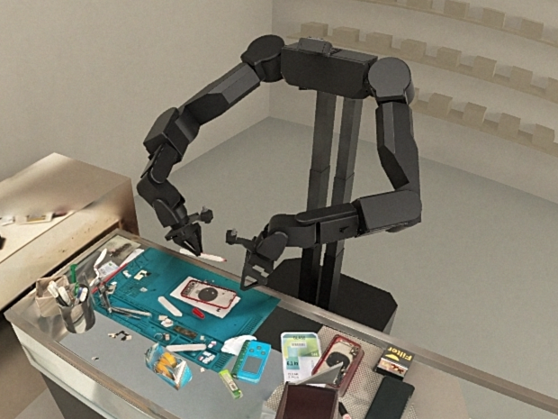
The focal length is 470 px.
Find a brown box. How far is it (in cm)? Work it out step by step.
Pixel: (314, 408)
Edge pixels: (281, 399), (338, 408)
Span in pixels = sqrt((338 - 281)**2 + (408 - 399)**2) = 58 px
Physical span ~ 11.9 cm
Distance from the camera = focal length * physical span / span in pixels = 470 * 11.9 / 58 = 96.4 cm
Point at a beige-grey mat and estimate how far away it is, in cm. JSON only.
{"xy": [442, 410], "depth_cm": 99.7}
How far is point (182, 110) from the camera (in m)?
1.305
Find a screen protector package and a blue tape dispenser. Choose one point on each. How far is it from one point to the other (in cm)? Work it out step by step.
Screen protector package: pixel (307, 355), depth ~ 110.5 cm
Blue tape dispenser: pixel (161, 360), depth ~ 102.7 cm
Offset across the image ~ 33.5 cm
Depth offset = 110.5 - 102.7 = 7.8 cm
Straight-line distance = sqrt(offset across the image**2 + depth offset**2) = sqrt(33.5**2 + 7.8**2) = 34.4 cm
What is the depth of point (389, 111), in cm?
114.4
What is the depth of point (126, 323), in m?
1.164
